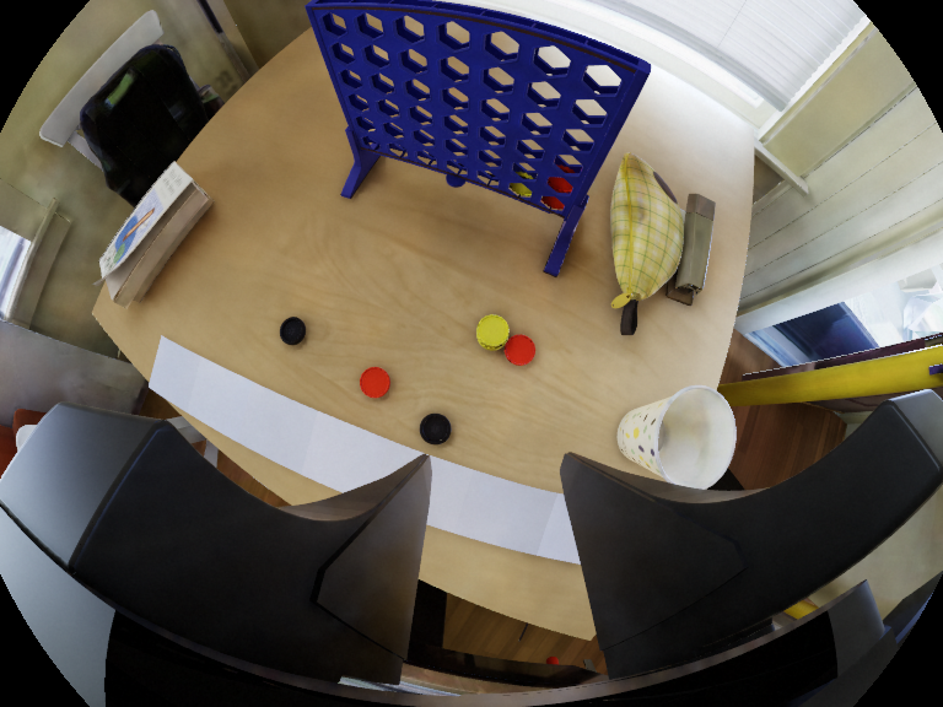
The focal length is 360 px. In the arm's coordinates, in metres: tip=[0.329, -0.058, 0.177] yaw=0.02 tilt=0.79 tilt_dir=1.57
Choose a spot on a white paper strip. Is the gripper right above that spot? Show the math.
White paper strip: at (330, 453)
Going straight down, the gripper lands at: (476, 430)
Error right in the image ≈ -0.153 m
Error up in the image ≈ -0.029 m
Image right, in the arm's axes = (cos(yaw), sin(yaw)) = (cos(0.02), sin(0.02)) = (1.000, 0.020)
Image up, in the arm's axes = (-sin(yaw), cos(yaw)) = (-0.020, 1.000)
Move = error right × image right + error up × image up = -0.153 × (1.000, 0.020) + (-0.029) × (-0.020, 1.000) = (-0.152, -0.032) m
Target = tip + move = (0.329, -0.058) + (-0.152, -0.032) = (0.177, -0.090) m
Length of the move = √((-0.152)² + (-0.032)²) = 0.155 m
Lined up (within 0.02 m)? 0.155 ≥ 0.02, so no
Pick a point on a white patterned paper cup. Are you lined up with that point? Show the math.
White patterned paper cup: at (695, 436)
Going straight down, the gripper lands at: (476, 430)
Error right in the image ≈ 0.215 m
Error up in the image ≈ -0.013 m
Image right, in the arm's axes = (cos(yaw), sin(yaw)) = (cos(0.02), sin(0.02)) = (1.000, 0.020)
Image up, in the arm's axes = (-sin(yaw), cos(yaw)) = (-0.020, 1.000)
Move = error right × image right + error up × image up = 0.215 × (1.000, 0.020) + (-0.013) × (-0.020, 1.000) = (0.215, -0.009) m
Target = tip + move = (0.329, -0.058) + (0.215, -0.009) = (0.544, -0.067) m
Length of the move = √(0.215² + (-0.009)²) = 0.215 m
Lined up (within 0.02 m)? 0.215 ≥ 0.02, so no
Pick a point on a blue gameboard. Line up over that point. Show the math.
Blue gameboard: at (435, 52)
Going straight down, the gripper lands at: (476, 430)
Error right in the image ≈ -0.036 m
Error up in the image ≈ 0.265 m
Image right, in the arm's axes = (cos(yaw), sin(yaw)) = (cos(0.02), sin(0.02)) = (1.000, 0.020)
Image up, in the arm's axes = (-sin(yaw), cos(yaw)) = (-0.020, 1.000)
Move = error right × image right + error up × image up = -0.036 × (1.000, 0.020) + 0.265 × (-0.020, 1.000) = (-0.041, 0.264) m
Target = tip + move = (0.329, -0.058) + (-0.041, 0.264) = (0.288, 0.206) m
Length of the move = √((-0.041)² + 0.264²) = 0.267 m
Lined up before the move (within 0.02 m)? 0.267 ≥ 0.02, so no
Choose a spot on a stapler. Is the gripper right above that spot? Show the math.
Stapler: at (694, 224)
Going straight down, the gripper lands at: (476, 430)
Error right in the image ≈ 0.254 m
Error up in the image ≈ 0.223 m
Image right, in the arm's axes = (cos(yaw), sin(yaw)) = (cos(0.02), sin(0.02)) = (1.000, 0.020)
Image up, in the arm's axes = (-sin(yaw), cos(yaw)) = (-0.020, 1.000)
Move = error right × image right + error up × image up = 0.254 × (1.000, 0.020) + 0.223 × (-0.020, 1.000) = (0.250, 0.228) m
Target = tip + move = (0.329, -0.058) + (0.250, 0.228) = (0.579, 0.170) m
Length of the move = √(0.250² + 0.228²) = 0.338 m
Lined up (within 0.02 m)? 0.338 ≥ 0.02, so no
